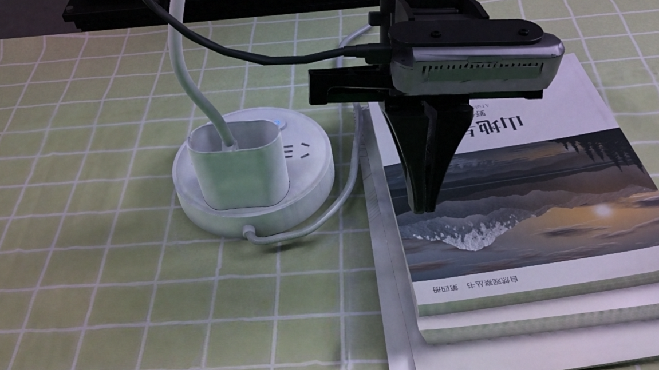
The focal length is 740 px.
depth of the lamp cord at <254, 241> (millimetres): 563
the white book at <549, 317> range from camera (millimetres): 478
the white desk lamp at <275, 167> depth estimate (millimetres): 547
